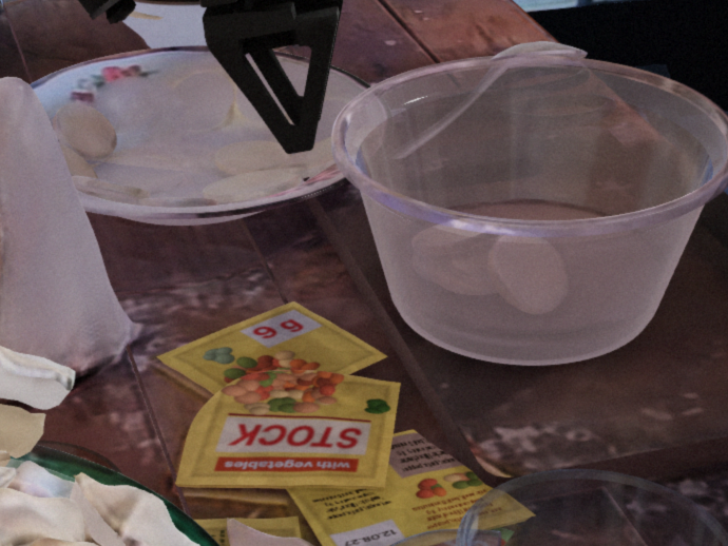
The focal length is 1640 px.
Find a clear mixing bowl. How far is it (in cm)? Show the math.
Location: (552, 223)
Opposite edges: (366, 210), (701, 210)
Size in pixels = 701 - 366 = 335 px
Actual size: about 14.1 cm
Depth = focal length * actual size / size in pixels = 1640 * 14.1 / 335 = 69.0 cm
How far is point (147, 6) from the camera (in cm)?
102.3
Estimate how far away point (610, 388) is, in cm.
71.0
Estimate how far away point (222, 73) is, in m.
0.983
